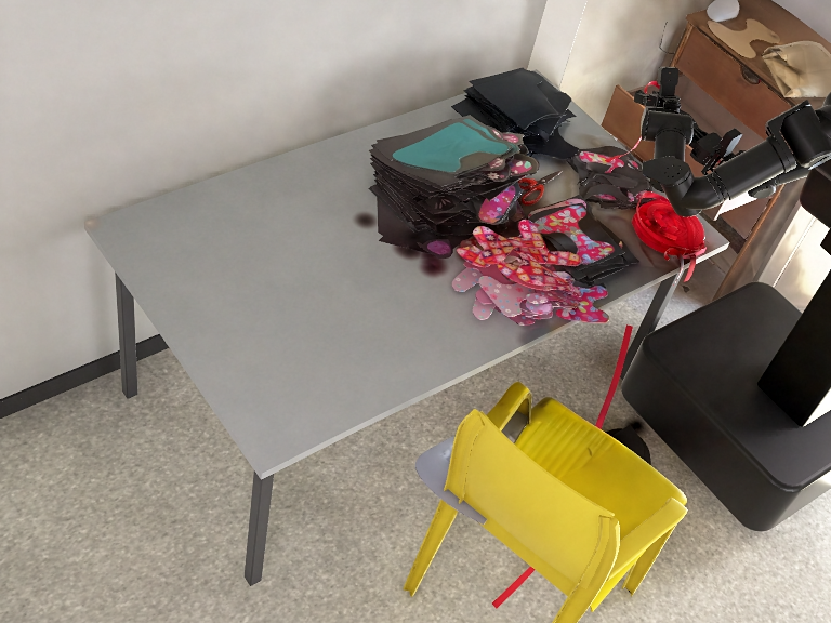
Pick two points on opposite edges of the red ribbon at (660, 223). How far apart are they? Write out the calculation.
Real size ≈ 22.0 cm
Endpoints: (636, 209), (705, 250)
Size in pixels = √((705 − 636)² + (250 − 209)²) = 80 px
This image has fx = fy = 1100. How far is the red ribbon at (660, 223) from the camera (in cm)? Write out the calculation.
Distance = focal length × real size / size in pixels = 1100 × 22.0 / 80 = 302.5 cm
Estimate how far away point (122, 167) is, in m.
2.711
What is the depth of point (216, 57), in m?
2.653
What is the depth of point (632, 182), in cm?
315.1
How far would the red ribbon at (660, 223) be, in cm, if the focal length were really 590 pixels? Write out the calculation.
Distance = focal length × real size / size in pixels = 590 × 22.0 / 80 = 162.2 cm
